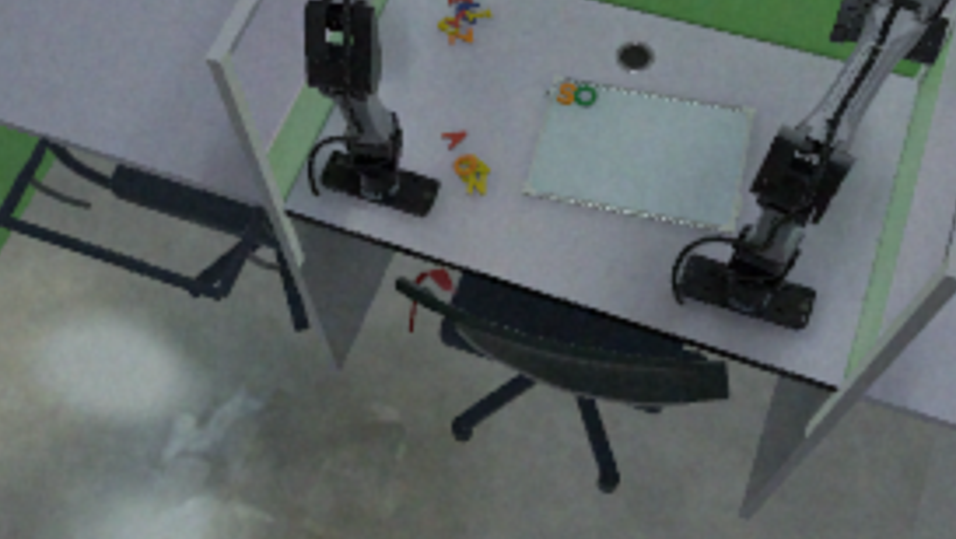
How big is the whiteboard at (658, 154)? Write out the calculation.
Real size ≈ 34.1 cm
Edge pixels: (539, 132), (742, 171)
Size in the image = √((742 - 539)² + (171 - 132)²) = 207 px
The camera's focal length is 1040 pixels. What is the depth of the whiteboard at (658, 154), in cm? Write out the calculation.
Distance = focal length × real size / size in the image = 1040 × 34.1 / 207 = 171.3 cm
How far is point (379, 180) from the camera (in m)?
1.70
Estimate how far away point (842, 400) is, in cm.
157.3
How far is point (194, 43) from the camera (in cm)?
193.4
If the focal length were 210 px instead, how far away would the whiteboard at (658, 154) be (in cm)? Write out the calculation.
Distance = focal length × real size / size in the image = 210 × 34.1 / 207 = 34.6 cm
